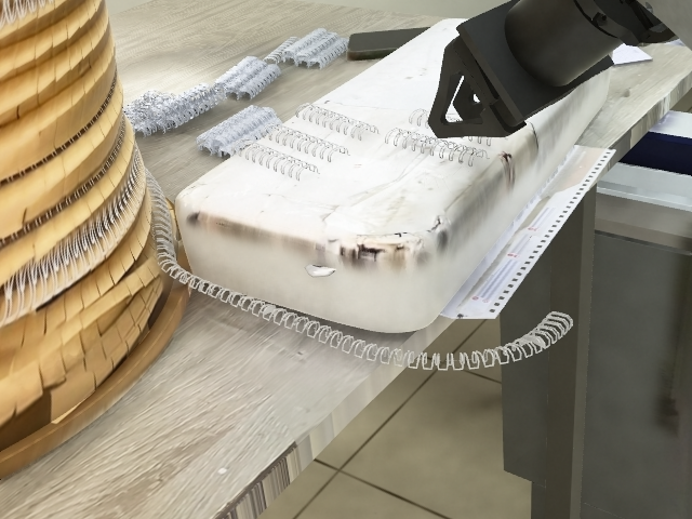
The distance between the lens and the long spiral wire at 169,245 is 67 cm.
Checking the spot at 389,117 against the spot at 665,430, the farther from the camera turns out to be the spot at 665,430.
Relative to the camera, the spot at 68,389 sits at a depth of 55 cm.
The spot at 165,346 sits 62 cm from the camera.
